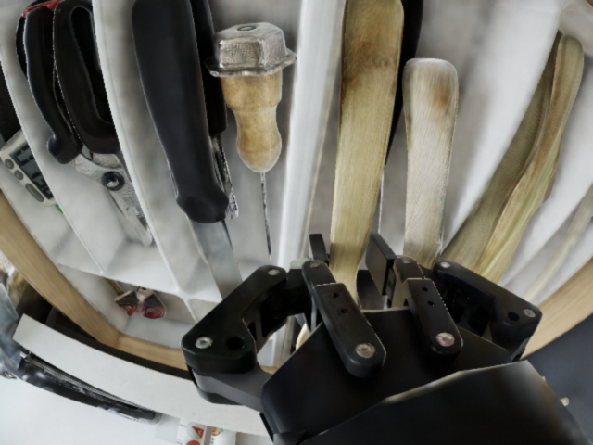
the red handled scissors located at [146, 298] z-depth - 34.7 cm
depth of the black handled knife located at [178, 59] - 9.7 cm
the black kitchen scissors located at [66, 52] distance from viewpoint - 9.0 cm
